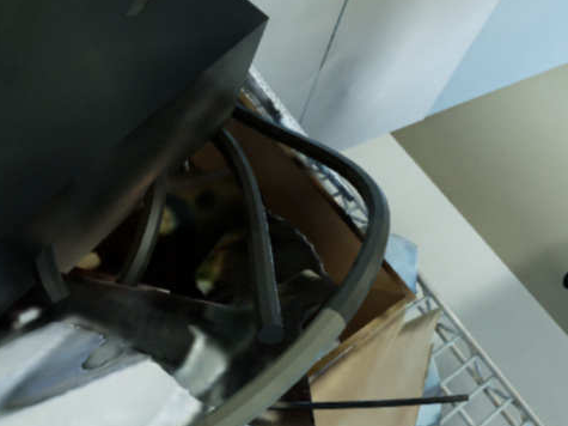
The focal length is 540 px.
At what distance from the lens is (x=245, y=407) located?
110mm

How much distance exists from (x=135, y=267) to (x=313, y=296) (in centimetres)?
5.5

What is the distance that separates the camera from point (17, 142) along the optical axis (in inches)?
4.78

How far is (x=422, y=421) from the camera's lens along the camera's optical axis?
1.173 feet

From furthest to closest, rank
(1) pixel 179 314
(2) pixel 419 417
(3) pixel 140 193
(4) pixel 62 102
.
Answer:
(2) pixel 419 417 → (3) pixel 140 193 → (1) pixel 179 314 → (4) pixel 62 102

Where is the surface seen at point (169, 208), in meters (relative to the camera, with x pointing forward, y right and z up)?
(0.250, -0.052, 0.002)

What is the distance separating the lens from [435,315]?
0.221 meters

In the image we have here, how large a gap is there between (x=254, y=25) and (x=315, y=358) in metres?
0.096

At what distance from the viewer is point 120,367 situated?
5.52 inches

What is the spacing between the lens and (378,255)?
0.133 metres

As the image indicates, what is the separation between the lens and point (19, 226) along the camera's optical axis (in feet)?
0.379

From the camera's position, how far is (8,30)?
0.132 meters

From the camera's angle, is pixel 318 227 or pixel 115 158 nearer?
pixel 115 158

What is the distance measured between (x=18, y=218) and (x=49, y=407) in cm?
4.7

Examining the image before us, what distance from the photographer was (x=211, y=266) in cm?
20.2

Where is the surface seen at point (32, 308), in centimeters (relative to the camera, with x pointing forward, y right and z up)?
(14.5, -6.6, -2.5)

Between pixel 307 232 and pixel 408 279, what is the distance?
0.227 metres

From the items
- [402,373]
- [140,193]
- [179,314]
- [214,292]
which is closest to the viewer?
[179,314]

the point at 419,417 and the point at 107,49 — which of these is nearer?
the point at 107,49

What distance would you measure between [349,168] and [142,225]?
68mm

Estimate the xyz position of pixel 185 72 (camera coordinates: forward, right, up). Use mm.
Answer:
(143, -26, 37)

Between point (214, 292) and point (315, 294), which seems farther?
point (214, 292)

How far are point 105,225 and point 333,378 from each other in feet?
0.289
